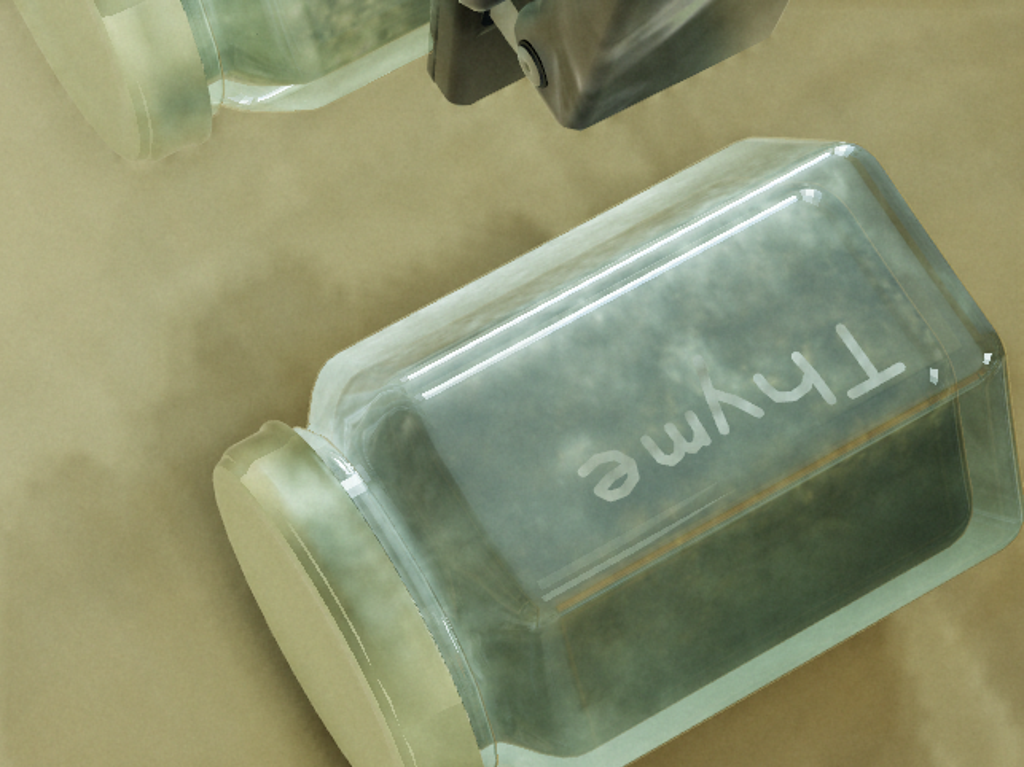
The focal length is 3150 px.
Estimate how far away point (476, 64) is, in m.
0.387
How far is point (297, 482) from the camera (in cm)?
38.2
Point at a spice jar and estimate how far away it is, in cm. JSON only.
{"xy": [785, 492], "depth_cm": 38.1}
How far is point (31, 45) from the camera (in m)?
0.461
